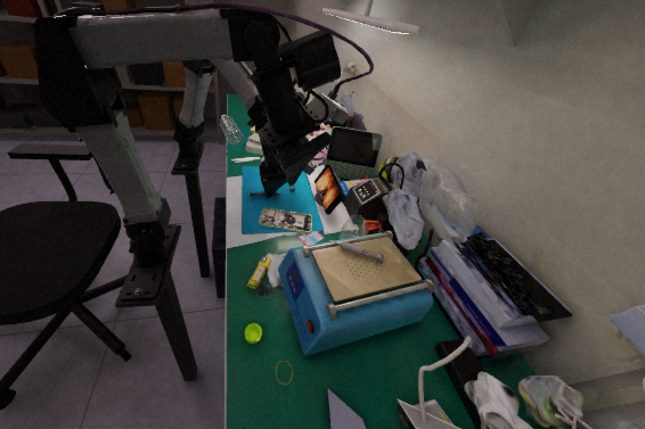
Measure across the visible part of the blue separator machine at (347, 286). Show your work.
Physical span ≈ 25.9 cm
Edges: (288, 305), (412, 267)
Span in pixels = √((412 - 288)² + (305 - 267)²) = 130 px
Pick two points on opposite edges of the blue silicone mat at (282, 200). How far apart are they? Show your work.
Physical span ≈ 22.7 cm
Edges: (241, 200), (314, 200)
Span in pixels = 314 - 241 = 73 px
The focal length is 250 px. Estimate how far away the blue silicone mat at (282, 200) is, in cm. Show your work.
Distance = focal length × physical span / span in pixels = 250 × 22.7 / 73 = 77.7 cm
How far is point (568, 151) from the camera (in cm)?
42.1
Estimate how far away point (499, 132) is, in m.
0.53
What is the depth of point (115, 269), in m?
1.35
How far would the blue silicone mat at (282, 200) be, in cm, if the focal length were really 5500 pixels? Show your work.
Distance = focal length × physical span / span in pixels = 5500 × 22.7 / 73 = 1710.3 cm
